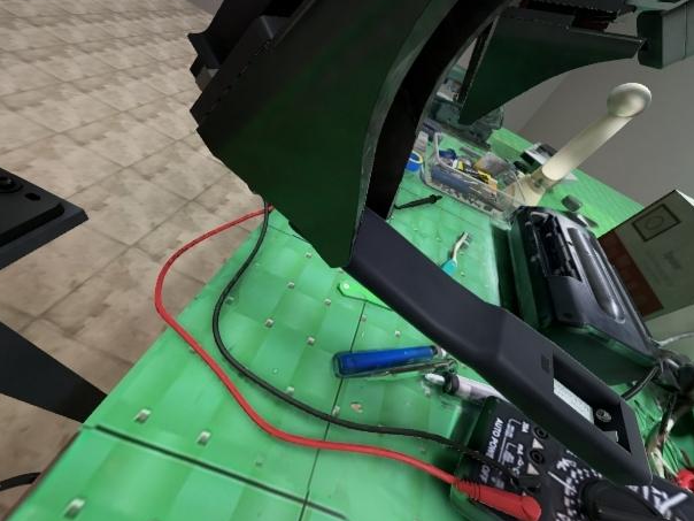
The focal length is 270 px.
depth at the cream cylindrical column at (619, 98)	35.8 cm
the surface at (333, 32) range from camera	5.9 cm
spatial distance the black radio at (565, 255) to the surface at (656, 167)	122.0 cm
the red test lead plug at (518, 510) camera depth	15.5 cm
